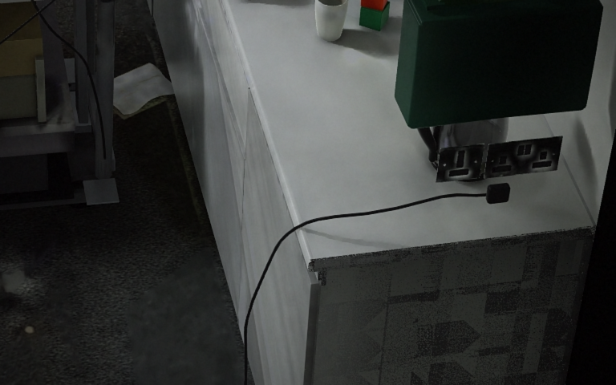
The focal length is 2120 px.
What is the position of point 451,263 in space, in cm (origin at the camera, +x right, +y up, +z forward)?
(28.4, -14.1, 419.5)

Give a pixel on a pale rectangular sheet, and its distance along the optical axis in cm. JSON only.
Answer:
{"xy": [154, 84], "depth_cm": 581.0}

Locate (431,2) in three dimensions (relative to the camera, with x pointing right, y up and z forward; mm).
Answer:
(220, 338, 3753)

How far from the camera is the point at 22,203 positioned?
538.1cm

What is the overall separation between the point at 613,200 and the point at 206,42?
4.109 ft

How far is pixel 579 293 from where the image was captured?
4.293 m

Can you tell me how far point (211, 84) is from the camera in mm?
5002

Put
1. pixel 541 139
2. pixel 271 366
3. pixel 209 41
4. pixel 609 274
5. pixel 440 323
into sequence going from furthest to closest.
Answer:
1. pixel 609 274
2. pixel 209 41
3. pixel 271 366
4. pixel 440 323
5. pixel 541 139

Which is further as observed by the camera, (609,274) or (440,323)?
(609,274)

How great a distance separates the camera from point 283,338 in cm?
444.9

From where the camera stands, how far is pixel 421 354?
14.139ft

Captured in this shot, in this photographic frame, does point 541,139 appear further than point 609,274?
No

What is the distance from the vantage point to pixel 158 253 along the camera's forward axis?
534.0 cm

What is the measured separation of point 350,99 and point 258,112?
196 mm

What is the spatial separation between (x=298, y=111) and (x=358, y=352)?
0.521 m

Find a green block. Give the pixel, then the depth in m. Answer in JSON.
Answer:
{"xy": [366, 14], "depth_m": 4.585}

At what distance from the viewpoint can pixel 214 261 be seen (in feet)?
17.478

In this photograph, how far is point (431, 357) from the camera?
437.1 cm

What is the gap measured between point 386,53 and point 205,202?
0.924 metres
